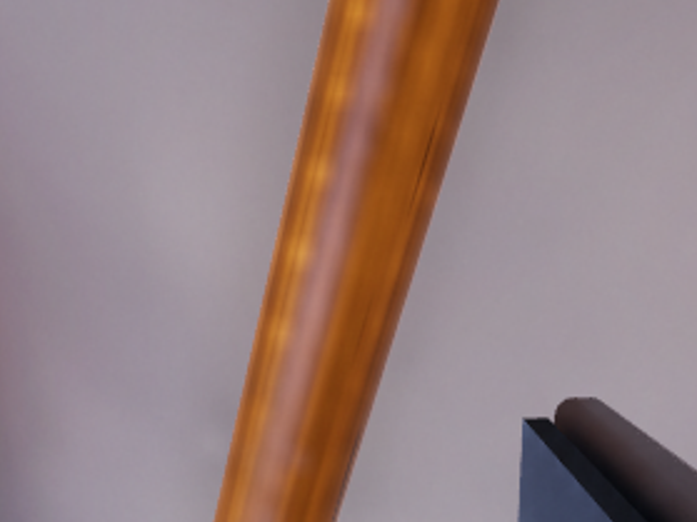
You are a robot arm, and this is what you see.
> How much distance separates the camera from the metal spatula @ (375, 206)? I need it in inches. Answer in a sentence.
The distance between the lens and the metal spatula @ (375, 206) is 4.9 in.
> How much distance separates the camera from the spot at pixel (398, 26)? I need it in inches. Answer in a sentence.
The distance between the lens and the spot at pixel (398, 26) is 4.5 in.
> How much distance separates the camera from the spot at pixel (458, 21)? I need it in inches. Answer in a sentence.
The distance between the lens and the spot at pixel (458, 21) is 4.5 in.
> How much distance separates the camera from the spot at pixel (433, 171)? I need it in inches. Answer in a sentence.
The distance between the lens and the spot at pixel (433, 171) is 4.9 in.
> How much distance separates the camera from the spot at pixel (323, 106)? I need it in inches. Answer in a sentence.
The distance between the lens and the spot at pixel (323, 106) is 4.8 in.
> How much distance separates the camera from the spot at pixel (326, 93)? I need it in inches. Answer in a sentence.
The distance between the lens and the spot at pixel (326, 93) is 4.8 in.
